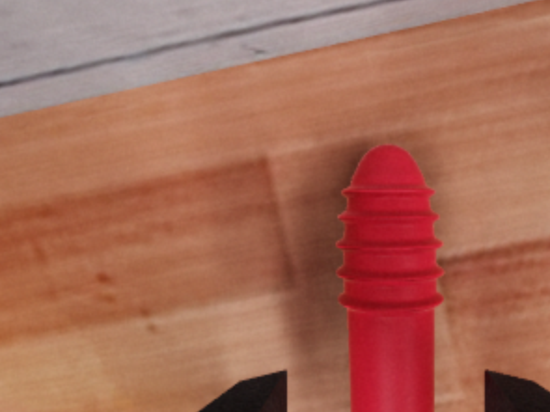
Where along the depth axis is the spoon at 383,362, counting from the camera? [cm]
Roughly 6.8 cm from the viewpoint.
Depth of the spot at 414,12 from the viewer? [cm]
Roughly 7.9 cm.
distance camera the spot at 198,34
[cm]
It's roughly 8.1 cm from the lens.
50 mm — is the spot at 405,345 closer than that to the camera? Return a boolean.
false
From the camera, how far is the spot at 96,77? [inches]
Somewhere near 3.8 in.
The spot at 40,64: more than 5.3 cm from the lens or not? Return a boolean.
true
